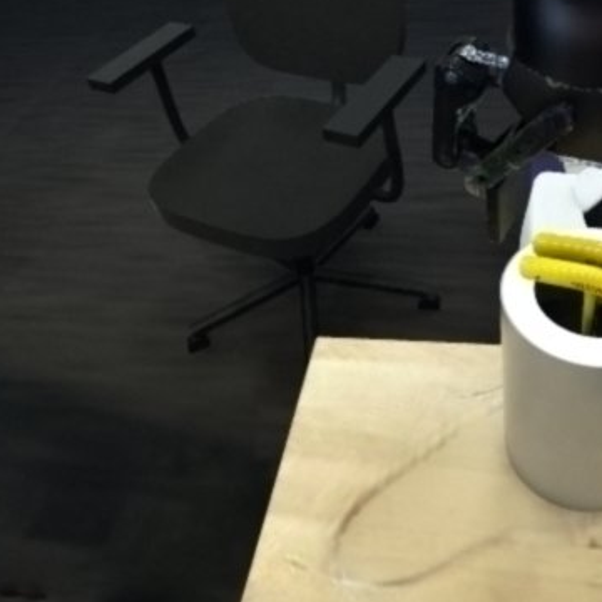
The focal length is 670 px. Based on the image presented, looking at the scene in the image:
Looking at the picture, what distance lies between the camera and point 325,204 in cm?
130.1

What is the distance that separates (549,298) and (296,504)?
0.22 meters

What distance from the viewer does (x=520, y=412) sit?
390 mm

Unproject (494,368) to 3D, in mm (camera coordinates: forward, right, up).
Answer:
(509, 148, -52)

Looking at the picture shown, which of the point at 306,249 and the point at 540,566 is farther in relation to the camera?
the point at 306,249

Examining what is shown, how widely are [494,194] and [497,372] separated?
0.754 ft

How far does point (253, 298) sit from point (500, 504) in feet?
4.21

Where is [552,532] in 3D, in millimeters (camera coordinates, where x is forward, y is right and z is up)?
(422, 158, -144)

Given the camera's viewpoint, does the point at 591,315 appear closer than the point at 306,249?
Yes

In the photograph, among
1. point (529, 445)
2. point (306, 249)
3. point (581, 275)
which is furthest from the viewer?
point (306, 249)

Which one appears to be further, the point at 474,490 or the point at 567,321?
the point at 474,490

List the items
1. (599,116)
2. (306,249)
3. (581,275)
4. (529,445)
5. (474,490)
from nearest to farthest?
(599,116)
(581,275)
(529,445)
(474,490)
(306,249)

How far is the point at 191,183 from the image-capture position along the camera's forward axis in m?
1.44

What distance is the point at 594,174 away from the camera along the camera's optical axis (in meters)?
0.62

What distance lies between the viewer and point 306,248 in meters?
1.28

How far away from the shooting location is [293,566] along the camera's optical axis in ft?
1.48

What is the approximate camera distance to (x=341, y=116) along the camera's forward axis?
1114mm

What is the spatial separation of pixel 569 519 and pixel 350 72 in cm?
117.4

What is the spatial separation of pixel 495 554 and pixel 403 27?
111.9 cm

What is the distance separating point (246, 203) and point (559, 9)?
1173 mm

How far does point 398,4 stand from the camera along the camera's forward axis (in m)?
1.24

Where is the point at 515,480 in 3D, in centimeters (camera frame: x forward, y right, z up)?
(44.9, 14.4, -11.9)

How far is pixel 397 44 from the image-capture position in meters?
1.30
